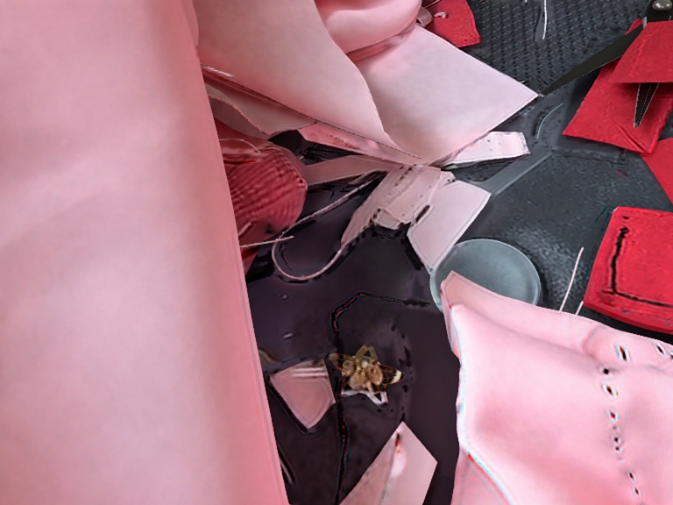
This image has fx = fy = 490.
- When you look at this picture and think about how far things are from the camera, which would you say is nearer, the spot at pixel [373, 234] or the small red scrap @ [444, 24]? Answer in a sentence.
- Depth-wise, of the spot at pixel [373, 234] and the small red scrap @ [444, 24], the nearer is the spot at pixel [373, 234].
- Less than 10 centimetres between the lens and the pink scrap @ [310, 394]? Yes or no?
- No
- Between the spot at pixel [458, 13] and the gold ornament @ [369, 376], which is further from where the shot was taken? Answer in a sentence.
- Of the gold ornament @ [369, 376] and the spot at pixel [458, 13], the one sitting further away is the spot at pixel [458, 13].
